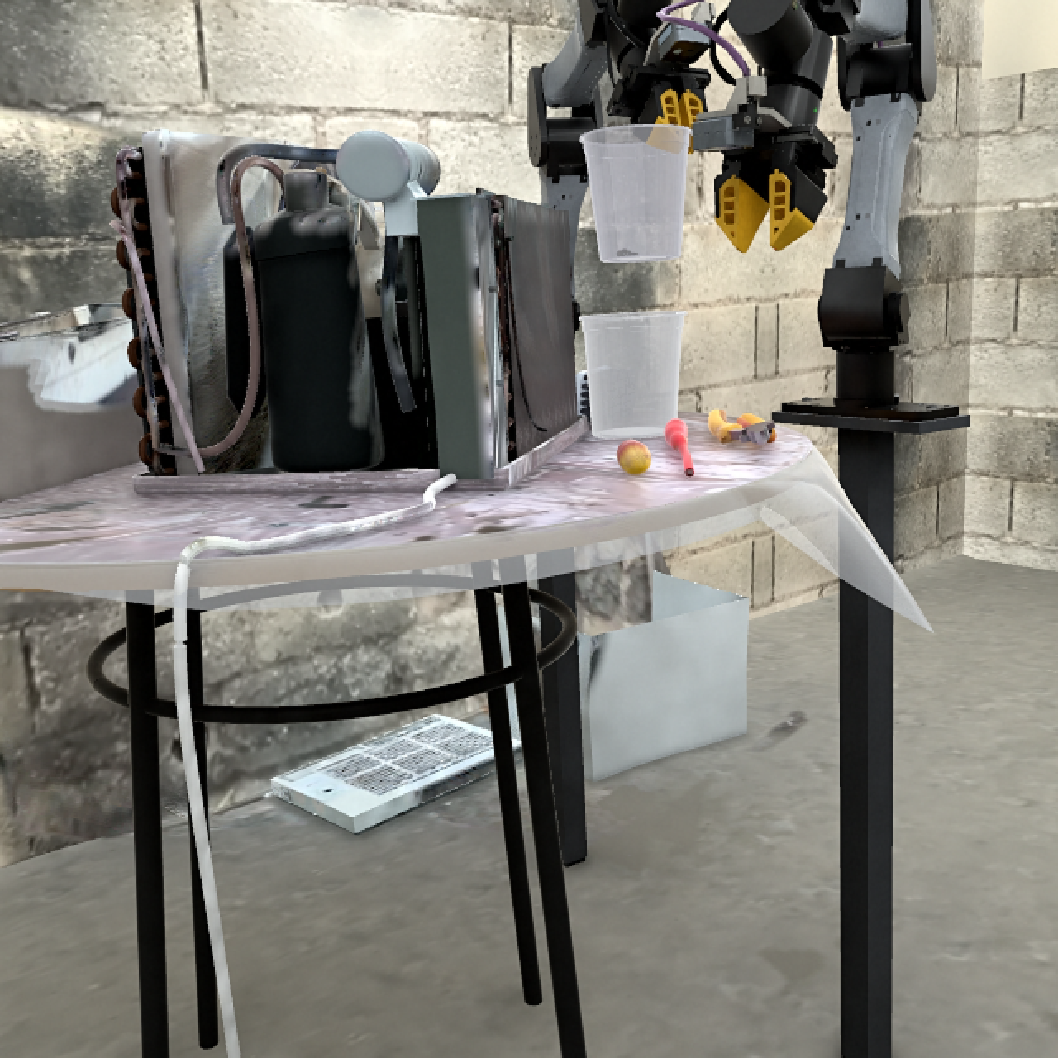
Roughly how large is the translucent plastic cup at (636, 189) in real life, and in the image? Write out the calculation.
True size ≈ 15.1 cm
Edge pixels: (636, 124), (636, 262)
Size in pixels = 262 − 124 = 138 px
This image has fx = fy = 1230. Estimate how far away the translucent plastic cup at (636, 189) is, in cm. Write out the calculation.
Distance from the camera = focal length × true size / size in pixels = 1230 × 15.1 / 138 = 134.6 cm
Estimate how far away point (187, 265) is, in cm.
106.0
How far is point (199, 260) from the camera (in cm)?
106.5
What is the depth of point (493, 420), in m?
0.98
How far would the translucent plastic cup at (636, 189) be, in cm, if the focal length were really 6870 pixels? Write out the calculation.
Distance from the camera = focal length × true size / size in pixels = 6870 × 15.1 / 138 = 751.7 cm
